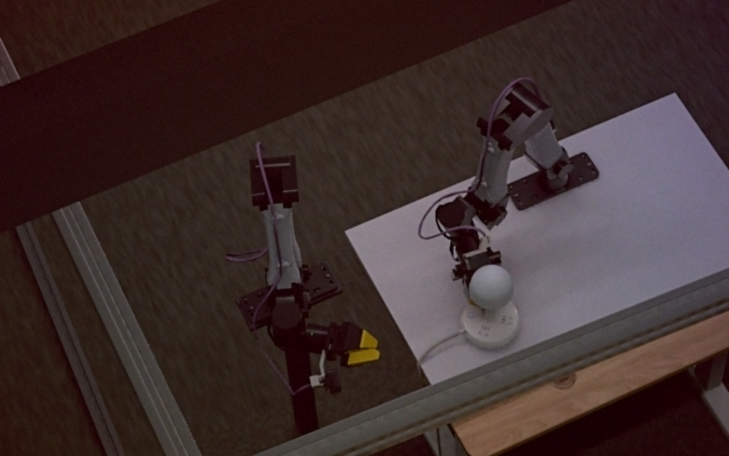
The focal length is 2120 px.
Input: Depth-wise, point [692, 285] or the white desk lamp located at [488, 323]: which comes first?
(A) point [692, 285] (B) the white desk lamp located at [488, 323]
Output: A
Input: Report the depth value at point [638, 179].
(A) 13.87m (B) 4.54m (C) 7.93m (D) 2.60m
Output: B
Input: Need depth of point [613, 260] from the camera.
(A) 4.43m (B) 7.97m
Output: A
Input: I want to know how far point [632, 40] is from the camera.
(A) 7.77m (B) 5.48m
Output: B
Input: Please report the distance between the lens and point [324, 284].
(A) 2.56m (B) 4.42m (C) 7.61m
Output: B
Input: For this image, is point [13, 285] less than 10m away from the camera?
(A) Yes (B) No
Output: A
